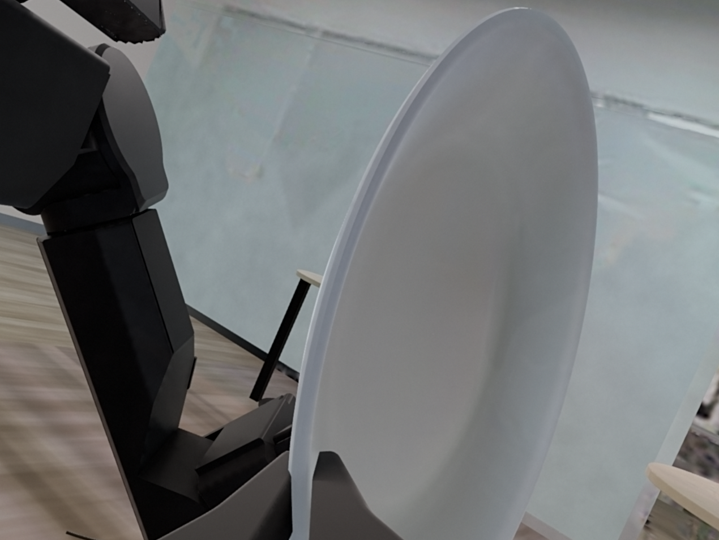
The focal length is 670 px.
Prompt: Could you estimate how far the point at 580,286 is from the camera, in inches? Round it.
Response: 9

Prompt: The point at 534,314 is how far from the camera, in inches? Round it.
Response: 9

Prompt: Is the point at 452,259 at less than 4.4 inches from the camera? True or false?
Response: False.

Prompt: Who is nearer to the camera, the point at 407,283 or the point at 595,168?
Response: point at 407,283

